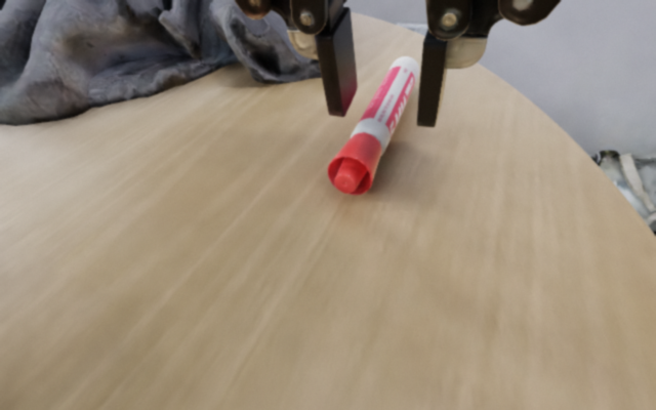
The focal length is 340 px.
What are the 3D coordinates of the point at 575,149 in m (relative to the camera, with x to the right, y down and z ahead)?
(0.114, -0.026, 0.158)

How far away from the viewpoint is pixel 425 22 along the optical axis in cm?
118.2

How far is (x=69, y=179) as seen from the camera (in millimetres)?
161

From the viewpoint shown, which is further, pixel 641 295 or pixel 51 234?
pixel 51 234

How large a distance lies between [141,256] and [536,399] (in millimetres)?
125

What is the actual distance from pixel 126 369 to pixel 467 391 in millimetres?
88

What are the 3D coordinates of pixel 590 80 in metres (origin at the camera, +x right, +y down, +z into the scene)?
(0.846, -0.401, 1.103)

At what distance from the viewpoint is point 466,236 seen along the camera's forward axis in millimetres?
121

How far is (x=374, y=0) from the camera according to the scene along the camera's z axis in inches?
47.35

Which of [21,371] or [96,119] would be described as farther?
[96,119]

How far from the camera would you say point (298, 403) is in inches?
3.26

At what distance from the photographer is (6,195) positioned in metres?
0.154

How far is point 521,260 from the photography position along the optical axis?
0.365ft

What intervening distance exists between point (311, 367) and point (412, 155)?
107 millimetres

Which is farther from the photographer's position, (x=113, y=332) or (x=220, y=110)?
(x=220, y=110)

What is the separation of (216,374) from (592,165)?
0.166 meters

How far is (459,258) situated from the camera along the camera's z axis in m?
0.113
